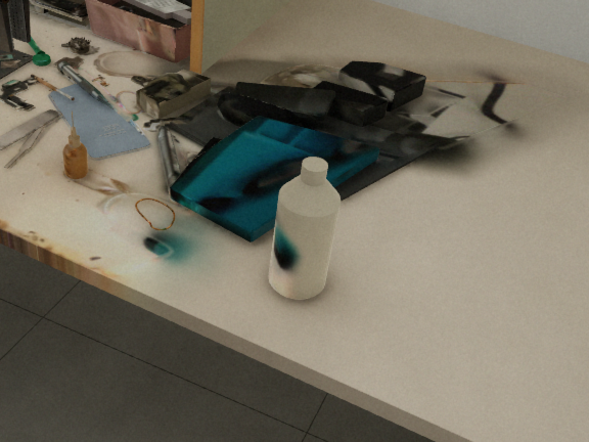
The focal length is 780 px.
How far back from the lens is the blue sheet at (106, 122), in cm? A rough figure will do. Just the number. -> 90
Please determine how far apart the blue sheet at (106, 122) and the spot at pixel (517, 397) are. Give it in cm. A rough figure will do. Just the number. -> 54
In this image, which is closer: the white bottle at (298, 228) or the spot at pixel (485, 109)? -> white bottle at (298, 228)
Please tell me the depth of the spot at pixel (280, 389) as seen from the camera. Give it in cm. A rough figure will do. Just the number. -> 155
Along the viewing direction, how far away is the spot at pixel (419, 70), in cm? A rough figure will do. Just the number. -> 110
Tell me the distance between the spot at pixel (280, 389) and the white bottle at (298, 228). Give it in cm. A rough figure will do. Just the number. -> 95
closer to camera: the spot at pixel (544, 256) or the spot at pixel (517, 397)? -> spot at pixel (517, 397)
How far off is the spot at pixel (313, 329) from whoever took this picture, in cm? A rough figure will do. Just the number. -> 69
